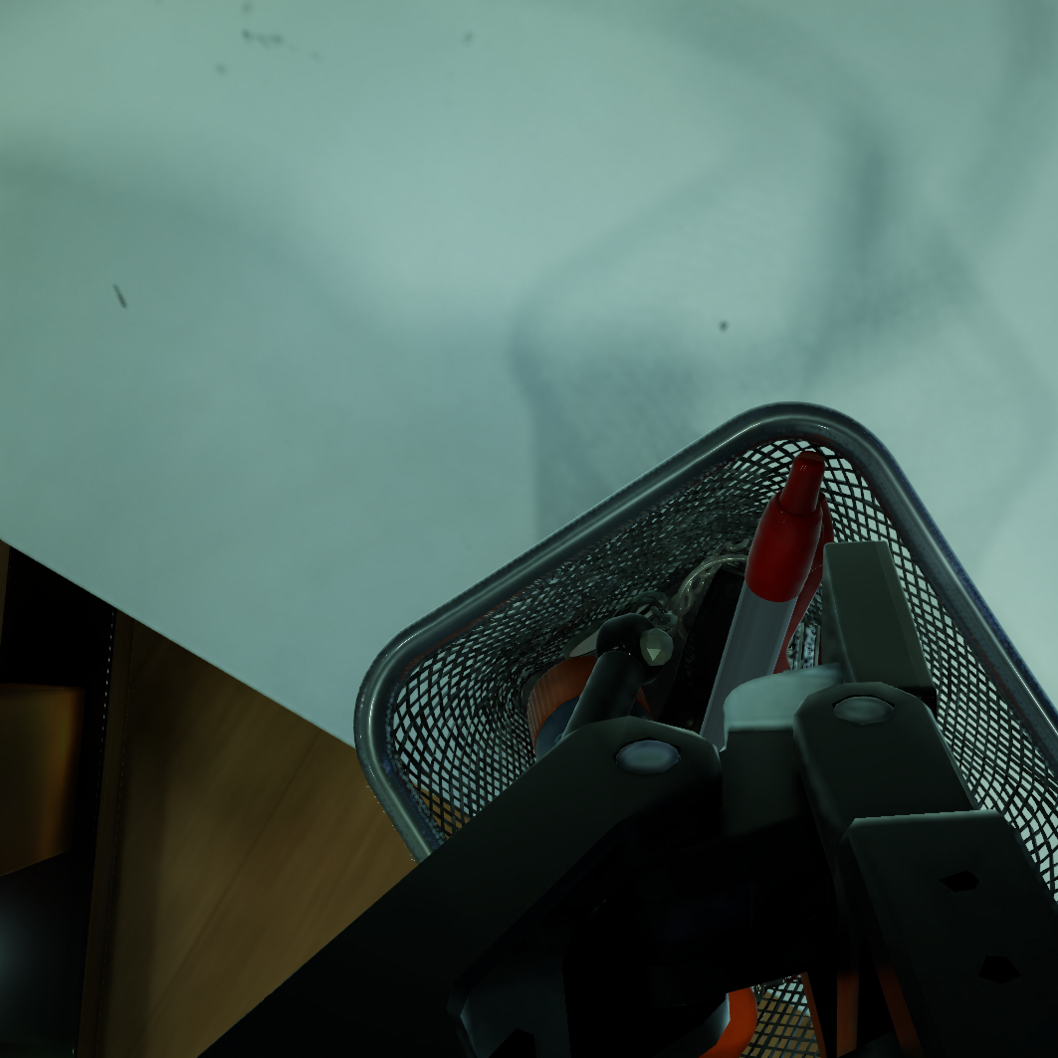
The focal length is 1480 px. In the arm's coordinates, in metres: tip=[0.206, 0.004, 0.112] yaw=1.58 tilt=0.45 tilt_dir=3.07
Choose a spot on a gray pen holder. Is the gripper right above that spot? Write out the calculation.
Gray pen holder: at (764, 424)
Going straight down, the gripper lands at: (808, 625)
Error right in the picture: about -0.018 m
Error up in the picture: about 0.032 m
Picture right, in the arm's axes = (cos(yaw), sin(yaw)) = (cos(1.58), sin(1.58)) = (-0.009, 1.000)
Picture up, in the arm's axes = (-sin(yaw), cos(yaw)) = (-1.000, -0.009)
Move = error right * picture right + error up * picture up = -0.018 * (-0.009, 1.000) + 0.032 * (-1.000, -0.009) = (-0.032, -0.018) m
New position = tip + move = (0.206, 0.004) + (-0.032, -0.018) = (0.174, -0.014) m
Distance to move = sqrt((-0.032)^2 + (-0.018)^2) = 0.037 m
Lined up (within 0.02 m)? 0.037 >= 0.02, so no
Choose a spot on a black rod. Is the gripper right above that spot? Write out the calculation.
Black rod: at (616, 643)
Going straight down, the gripper lands at: (808, 625)
Error right in the picture: about -0.044 m
Error up in the picture: about -0.003 m
Picture right, in the arm's axes = (cos(yaw), sin(yaw)) = (cos(1.58), sin(1.58)) = (-0.009, 1.000)
Picture up, in the arm's axes = (-sin(yaw), cos(yaw)) = (-1.000, -0.009)
Move = error right * picture right + error up * picture up = -0.044 * (-0.009, 1.000) + (-0.003) * (-1.000, -0.009) = (0.003, -0.044) m
New position = tip + move = (0.206, 0.004) + (0.003, -0.044) = (0.209, -0.040) m
Distance to move = sqrt(0.003^2 + (-0.044)^2) = 0.044 m
Lined up (within 0.02 m)? 0.044 >= 0.02, so no
